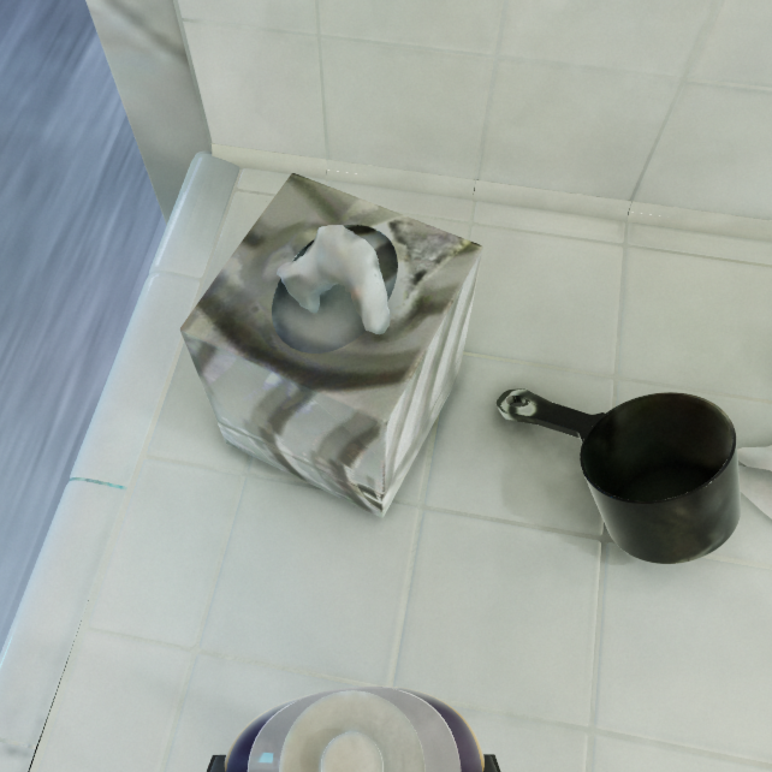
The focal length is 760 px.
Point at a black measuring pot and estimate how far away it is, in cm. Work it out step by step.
Location: (652, 461)
Endpoints: (616, 543), (619, 404)
Size in pixels = sqrt((619 - 616)**2 + (543 - 404)**2) = 139 px
Physical size ~ 7.9 cm
Depth = focal length * physical size / size in pixels = 760 * 7.9 / 139 = 43.2 cm
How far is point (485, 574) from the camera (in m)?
0.447
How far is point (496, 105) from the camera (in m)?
0.495
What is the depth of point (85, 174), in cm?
178.7
